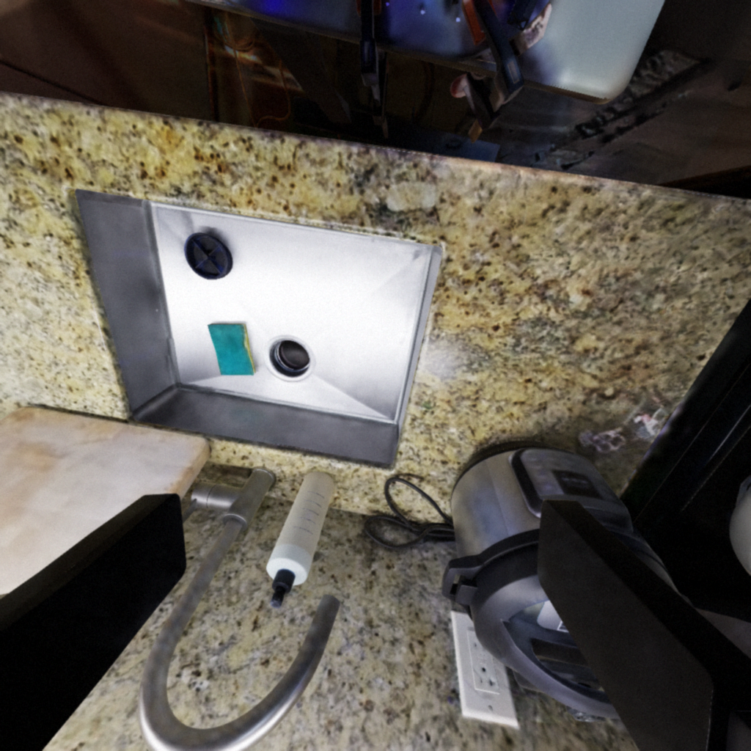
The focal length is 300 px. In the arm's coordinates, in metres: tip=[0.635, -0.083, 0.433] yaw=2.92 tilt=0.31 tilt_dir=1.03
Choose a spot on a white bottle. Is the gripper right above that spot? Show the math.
White bottle: at (289, 548)
Going straight down, the gripper lands at: (401, 276)
Offset right in the image ≈ -0.142 m
Offset up in the image ≈ -0.340 m
Image right, in the arm's axes = (cos(yaw), sin(yaw)) = (cos(2.92), sin(2.92)) = (-0.976, 0.220)
Image up, in the arm's axes = (-sin(yaw), cos(yaw)) = (-0.220, -0.976)
Move = offset right × image right + offset up × image up = -0.142 × (-0.976, 0.220) + (-0.340) × (-0.220, -0.976) = (0.213, 0.301) m
Target = tip + move = (0.635, -0.083) + (0.213, 0.301) = (0.848, 0.218) m
Length of the move = √(0.213² + 0.301²) = 0.369 m
Lined up (within 0.02 m)? 0.369 ≥ 0.02, so no
